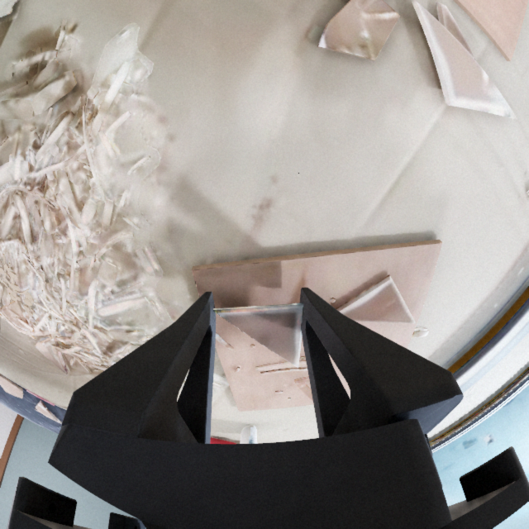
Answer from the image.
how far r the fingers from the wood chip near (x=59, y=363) 6.6 inches
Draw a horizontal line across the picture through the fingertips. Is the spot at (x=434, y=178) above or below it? above
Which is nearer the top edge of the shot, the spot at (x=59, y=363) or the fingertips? the fingertips
